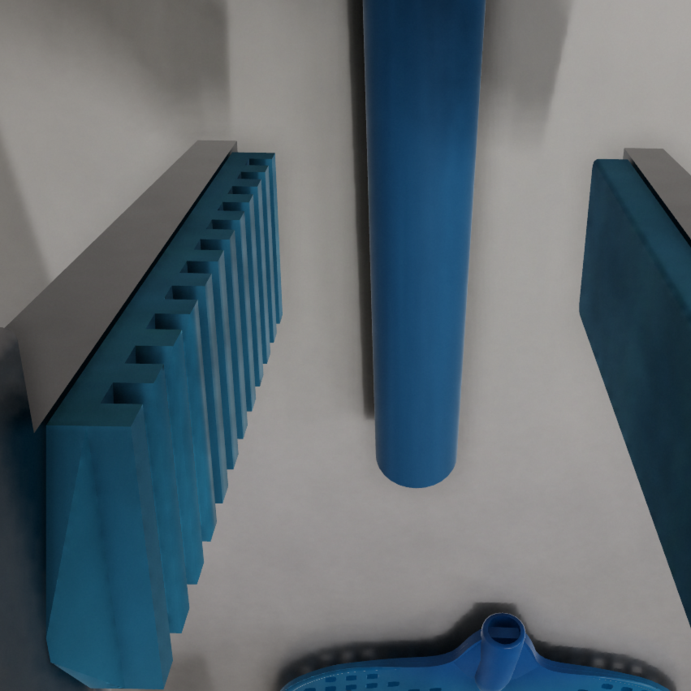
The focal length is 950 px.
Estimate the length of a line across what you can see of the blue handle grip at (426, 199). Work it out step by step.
True size ~ 1.2 cm
Edges: (368, 199), (473, 199)
Size in the image = 473 - 368 = 105 px
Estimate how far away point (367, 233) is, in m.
0.124
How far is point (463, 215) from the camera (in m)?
0.108
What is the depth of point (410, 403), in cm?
12.7
